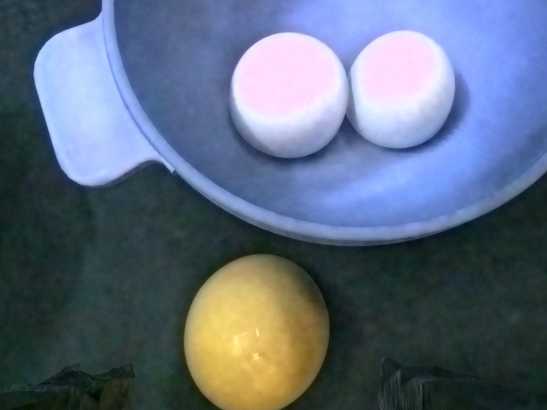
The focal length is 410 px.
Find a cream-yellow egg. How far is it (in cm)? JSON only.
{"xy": [241, 357], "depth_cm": 9.4}
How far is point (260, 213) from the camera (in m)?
0.084
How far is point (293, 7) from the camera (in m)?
0.155
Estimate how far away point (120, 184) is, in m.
0.140
